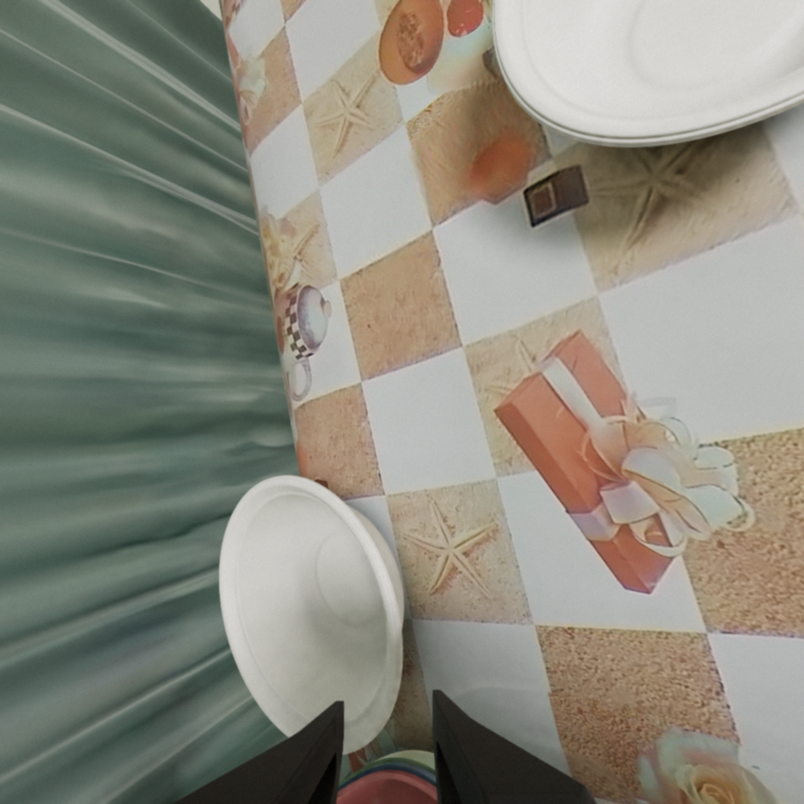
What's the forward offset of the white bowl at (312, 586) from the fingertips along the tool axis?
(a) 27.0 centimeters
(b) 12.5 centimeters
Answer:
(b)
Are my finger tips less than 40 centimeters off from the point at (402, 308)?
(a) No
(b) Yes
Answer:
(b)
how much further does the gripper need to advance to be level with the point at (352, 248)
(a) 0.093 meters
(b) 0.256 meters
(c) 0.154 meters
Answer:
(a)
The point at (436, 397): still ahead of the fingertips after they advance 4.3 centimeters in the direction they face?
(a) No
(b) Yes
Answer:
(b)
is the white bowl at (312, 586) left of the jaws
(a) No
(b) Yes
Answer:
(b)
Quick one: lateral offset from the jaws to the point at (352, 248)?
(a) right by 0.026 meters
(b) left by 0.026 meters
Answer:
(b)
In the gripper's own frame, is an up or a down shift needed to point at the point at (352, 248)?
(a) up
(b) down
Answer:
(a)
